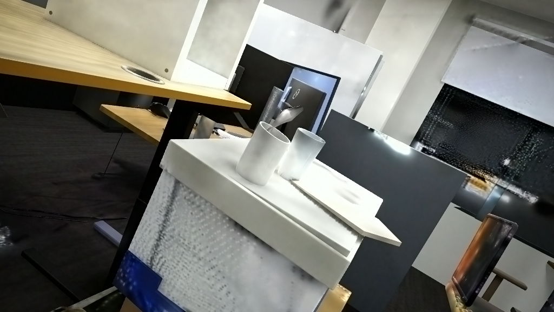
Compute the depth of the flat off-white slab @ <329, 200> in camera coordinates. Around 61 cm
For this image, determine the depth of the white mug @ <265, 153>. Around 53 cm
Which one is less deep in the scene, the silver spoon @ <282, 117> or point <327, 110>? The silver spoon @ <282, 117>
